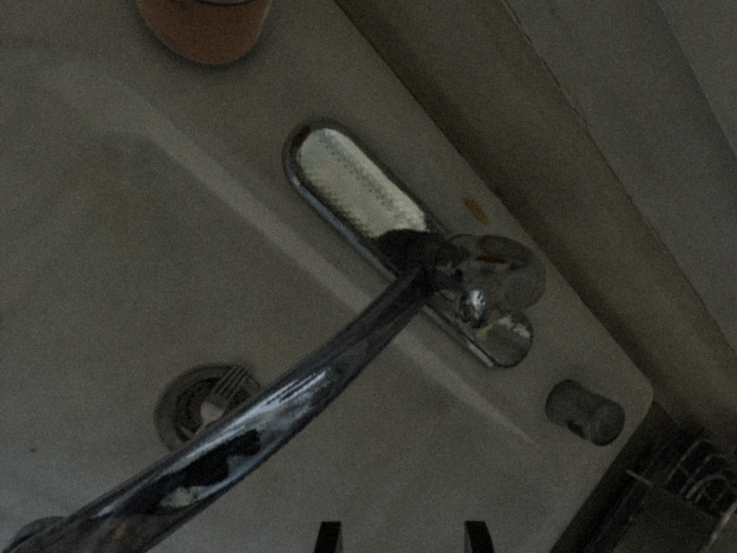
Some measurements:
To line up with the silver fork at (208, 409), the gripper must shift left.
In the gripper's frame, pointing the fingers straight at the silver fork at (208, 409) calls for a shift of 21.6 cm left and 7.9 cm down.
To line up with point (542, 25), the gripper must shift right.
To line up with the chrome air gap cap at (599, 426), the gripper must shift right.
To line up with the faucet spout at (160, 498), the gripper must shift left.
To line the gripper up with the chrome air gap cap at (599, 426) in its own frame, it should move 16.6 cm right and 4.8 cm down.
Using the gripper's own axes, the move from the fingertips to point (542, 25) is 7.8 cm right, 22.4 cm up and 13.8 cm forward.
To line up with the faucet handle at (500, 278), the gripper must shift right.
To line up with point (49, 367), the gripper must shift left.
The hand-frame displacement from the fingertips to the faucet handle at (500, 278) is 3.7 cm right, 9.0 cm up and 3.1 cm forward.
